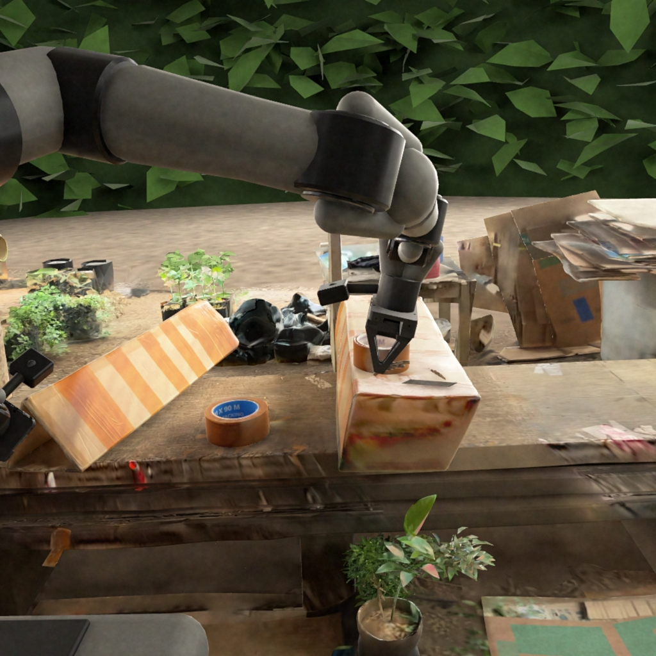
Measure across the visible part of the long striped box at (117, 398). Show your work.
Physical size ~ 14.0 cm
Opposite edges: (96, 358), (135, 429)
Size in the image = sqrt((135 - 96)**2 + (429 - 358)**2) = 81 px
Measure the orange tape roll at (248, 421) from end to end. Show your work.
Physical size ~ 10.5 cm
Opposite edges: (205, 424), (269, 419)
Size in the image = sqrt((269 - 205)**2 + (424 - 419)**2) = 64 px
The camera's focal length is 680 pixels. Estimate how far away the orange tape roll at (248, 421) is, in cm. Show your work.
Distance = focal length * physical size / size in the image = 680 * 10.5 / 64 = 111.6 cm
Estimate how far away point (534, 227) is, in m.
2.26
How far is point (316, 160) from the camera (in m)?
0.53
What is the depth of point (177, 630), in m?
0.80
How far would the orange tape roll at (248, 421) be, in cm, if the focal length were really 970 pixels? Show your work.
Distance = focal length * physical size / size in the image = 970 * 10.5 / 64 = 159.1 cm
